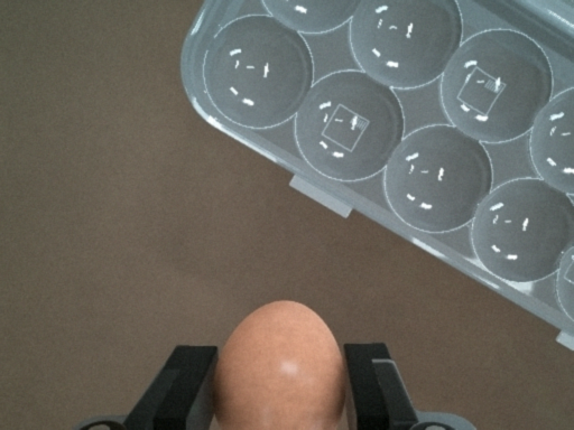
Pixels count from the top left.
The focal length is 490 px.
So how far away from us is point [355, 382] in this picture? Use a full sentence.
From where the picture was taken, point [355, 382] is about 5in away.
depth from camera for point [179, 392]
Use a full sentence.
Point [179, 392] lies at roughly 5in from the camera.
I'm trying to figure out if point [7, 329] or point [232, 365] is closer to the camera. Which? Use a full sentence.
Comparing point [7, 329] and point [232, 365], the smaller distance from the camera belongs to point [232, 365].
is point [301, 401] nearer to camera compared to point [183, 25]
Yes.
Point [43, 338] — depth? Use a full sentence.
Point [43, 338] appears at a camera distance of 10in.
